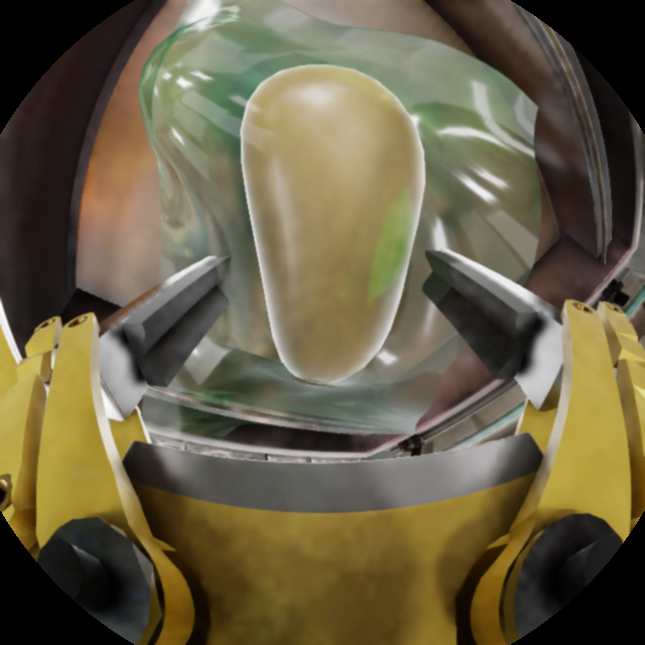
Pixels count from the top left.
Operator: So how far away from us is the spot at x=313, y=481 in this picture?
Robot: 0.8 inches
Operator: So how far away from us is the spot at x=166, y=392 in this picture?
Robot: 6.2 inches
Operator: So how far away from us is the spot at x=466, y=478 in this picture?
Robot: 0.7 inches
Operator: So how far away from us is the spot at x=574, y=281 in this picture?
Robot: 6.5 inches
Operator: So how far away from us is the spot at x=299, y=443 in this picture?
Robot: 10.3 inches
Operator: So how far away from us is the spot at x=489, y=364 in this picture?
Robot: 2.4 inches
